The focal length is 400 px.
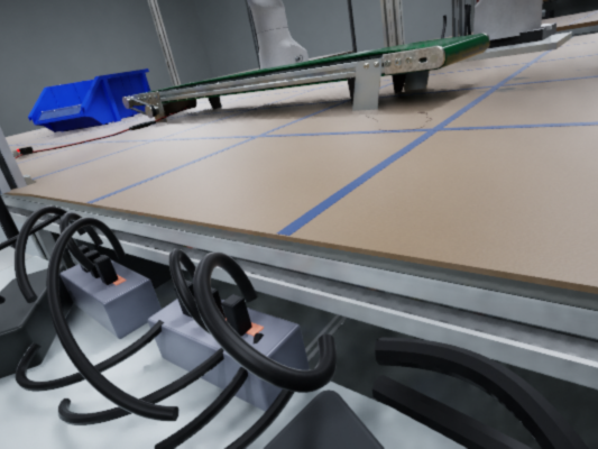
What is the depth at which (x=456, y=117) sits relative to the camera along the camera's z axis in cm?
42.6

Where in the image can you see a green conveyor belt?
(434, 56)

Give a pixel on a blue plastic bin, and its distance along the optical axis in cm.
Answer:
(94, 93), 114.2 cm

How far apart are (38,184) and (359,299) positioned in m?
0.469

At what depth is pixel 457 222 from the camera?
0.204m

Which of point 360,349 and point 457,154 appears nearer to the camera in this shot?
point 457,154

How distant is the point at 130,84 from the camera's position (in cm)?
128.1

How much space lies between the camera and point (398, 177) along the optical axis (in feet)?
0.929

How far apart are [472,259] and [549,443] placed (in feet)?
0.248

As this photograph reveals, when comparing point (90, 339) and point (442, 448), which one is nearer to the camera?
point (442, 448)

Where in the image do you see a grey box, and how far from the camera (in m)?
(111, 296), 0.299 m

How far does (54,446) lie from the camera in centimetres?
22.4

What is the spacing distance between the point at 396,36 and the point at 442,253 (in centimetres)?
130.1

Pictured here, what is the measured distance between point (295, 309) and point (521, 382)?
1216 millimetres

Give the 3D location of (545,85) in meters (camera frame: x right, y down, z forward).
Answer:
(0.306, -0.172, 0.495)

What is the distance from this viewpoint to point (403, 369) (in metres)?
0.997

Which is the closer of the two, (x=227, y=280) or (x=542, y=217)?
(x=542, y=217)

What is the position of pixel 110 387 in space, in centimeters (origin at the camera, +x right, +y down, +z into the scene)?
(-7.8, 6.8, 16.7)

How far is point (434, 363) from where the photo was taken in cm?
14.8

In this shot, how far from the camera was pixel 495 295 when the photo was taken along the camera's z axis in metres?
0.174
